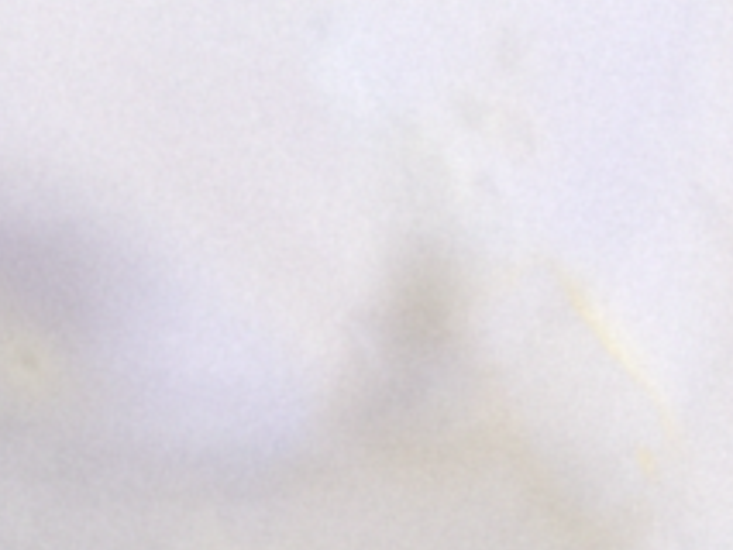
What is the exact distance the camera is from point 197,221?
0.199 metres

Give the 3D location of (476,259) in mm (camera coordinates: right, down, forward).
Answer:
(17, -2, 194)

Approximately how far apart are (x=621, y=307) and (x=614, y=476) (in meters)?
0.025

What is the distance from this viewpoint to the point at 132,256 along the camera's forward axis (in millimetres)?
201

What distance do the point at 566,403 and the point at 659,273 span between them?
2.4 cm

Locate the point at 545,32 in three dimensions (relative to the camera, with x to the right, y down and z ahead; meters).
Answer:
(0.027, -0.036, 0.191)

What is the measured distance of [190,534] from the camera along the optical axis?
19.8 centimetres

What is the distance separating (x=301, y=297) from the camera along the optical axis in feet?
0.649

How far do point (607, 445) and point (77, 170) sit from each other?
93 millimetres

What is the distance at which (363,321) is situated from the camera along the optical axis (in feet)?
0.646

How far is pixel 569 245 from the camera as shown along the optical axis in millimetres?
192

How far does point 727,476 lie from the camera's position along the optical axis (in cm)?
17.9

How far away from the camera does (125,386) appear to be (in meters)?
0.202

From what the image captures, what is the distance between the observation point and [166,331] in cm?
20.1

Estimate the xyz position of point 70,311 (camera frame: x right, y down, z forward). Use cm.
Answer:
(-4.8, 0.6, 20.2)
